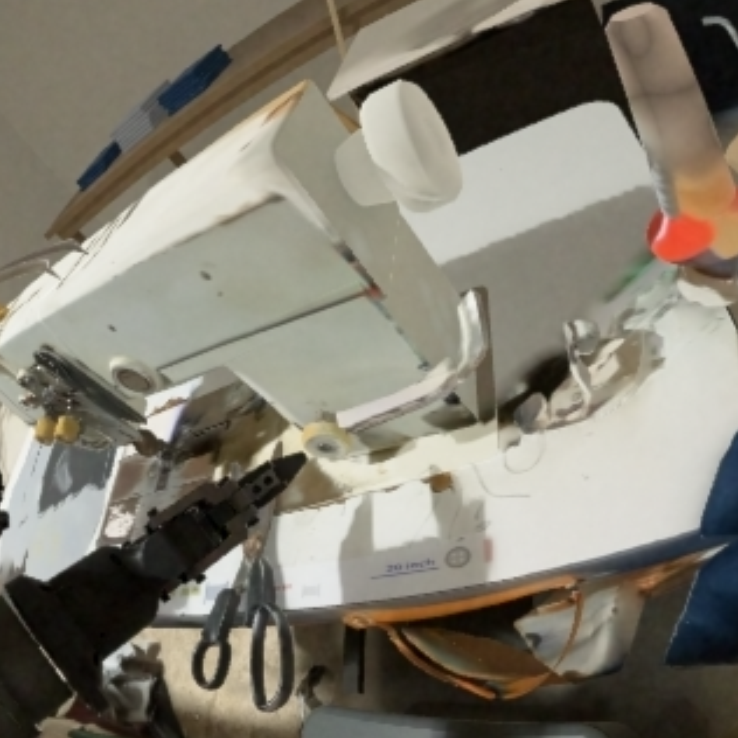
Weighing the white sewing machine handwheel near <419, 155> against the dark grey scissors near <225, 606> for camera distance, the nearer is the white sewing machine handwheel.
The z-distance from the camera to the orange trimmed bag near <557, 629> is 40.4 centimetres.
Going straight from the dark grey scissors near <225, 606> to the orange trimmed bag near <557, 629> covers 26.6 centimetres.
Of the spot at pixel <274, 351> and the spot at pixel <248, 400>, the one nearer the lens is the spot at pixel <274, 351>.
